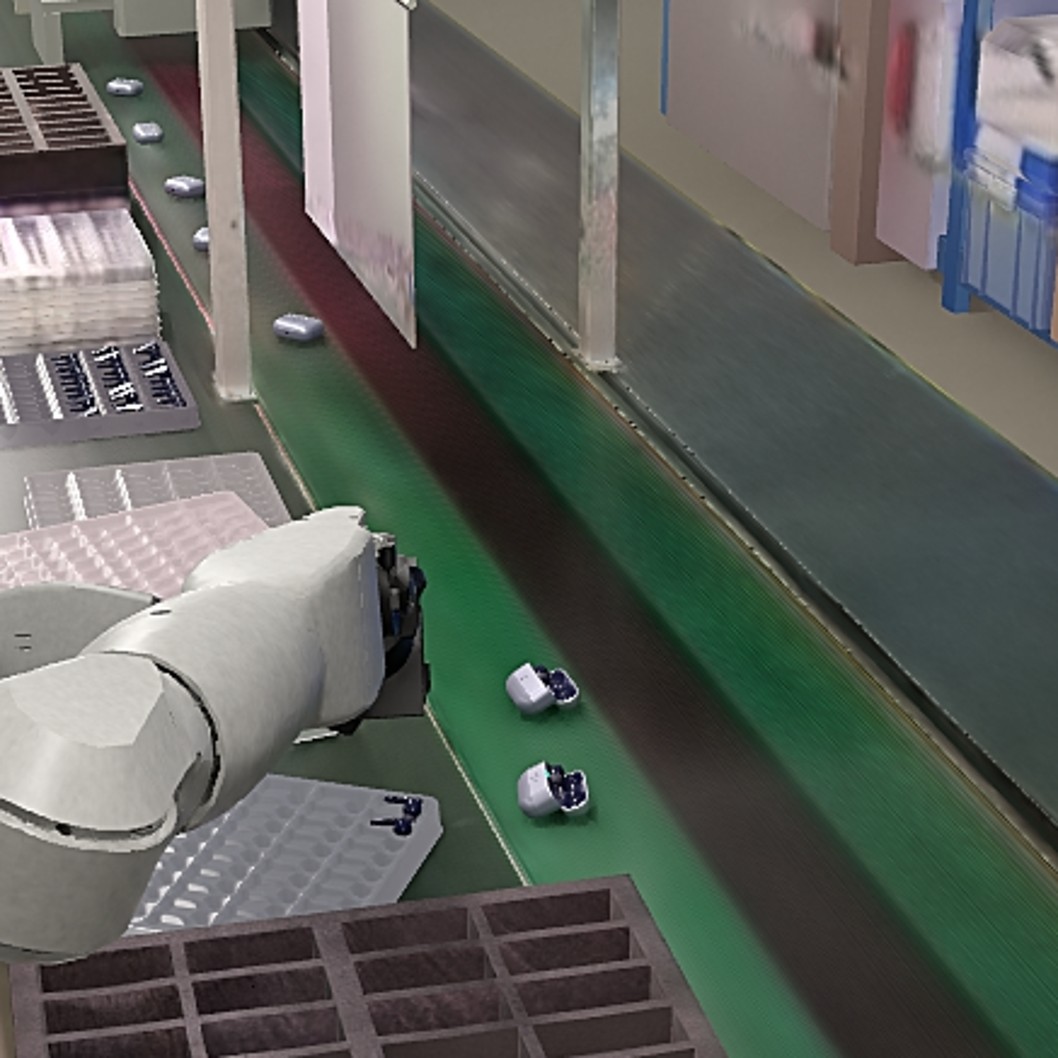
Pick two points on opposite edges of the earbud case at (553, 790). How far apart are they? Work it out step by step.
Real size ≈ 5.7 cm
Edges: (518, 790), (588, 790)
Size in the image = 588 - 518 = 70 px
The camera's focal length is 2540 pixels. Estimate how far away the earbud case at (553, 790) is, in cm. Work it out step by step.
Distance from the camera = focal length · real size / size in the image = 2540 · 5.7 / 70 = 206.8 cm
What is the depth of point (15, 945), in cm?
105.7
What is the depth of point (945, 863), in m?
1.970
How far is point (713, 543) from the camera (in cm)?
255.3
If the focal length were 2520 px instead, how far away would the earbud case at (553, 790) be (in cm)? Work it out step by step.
Distance from the camera = focal length · real size / size in the image = 2520 · 5.7 / 70 = 205.2 cm
